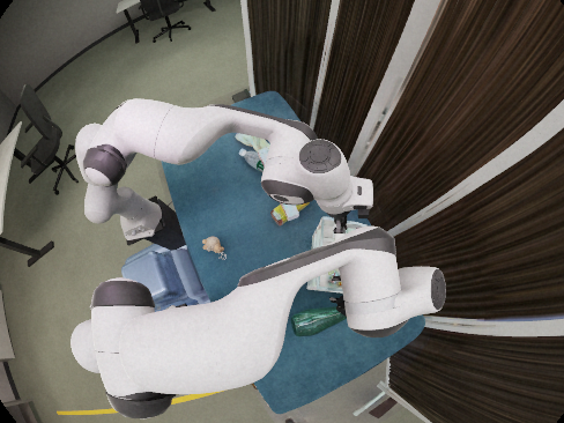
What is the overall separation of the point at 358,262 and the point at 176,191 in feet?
3.004

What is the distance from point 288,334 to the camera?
0.804 meters

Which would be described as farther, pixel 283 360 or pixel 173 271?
pixel 173 271

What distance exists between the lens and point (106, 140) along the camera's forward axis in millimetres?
363

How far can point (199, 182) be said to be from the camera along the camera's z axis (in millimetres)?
1015

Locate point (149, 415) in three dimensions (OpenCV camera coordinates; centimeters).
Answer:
(-17.7, 27.1, 19.6)

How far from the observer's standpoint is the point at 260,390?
0.728 meters

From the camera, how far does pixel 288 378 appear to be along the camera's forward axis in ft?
2.442

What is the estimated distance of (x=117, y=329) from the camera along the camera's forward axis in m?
0.229

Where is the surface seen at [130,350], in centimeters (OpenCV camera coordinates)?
(-15.3, 13.9, 17.5)

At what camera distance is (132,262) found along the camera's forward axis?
2.845ft

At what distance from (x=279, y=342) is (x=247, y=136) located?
975 mm

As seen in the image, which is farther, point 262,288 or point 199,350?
point 262,288

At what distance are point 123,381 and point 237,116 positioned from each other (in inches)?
18.95

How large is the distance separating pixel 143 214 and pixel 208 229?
0.916 ft

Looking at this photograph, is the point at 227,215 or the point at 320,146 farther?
the point at 227,215

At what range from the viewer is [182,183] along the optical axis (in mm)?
1016
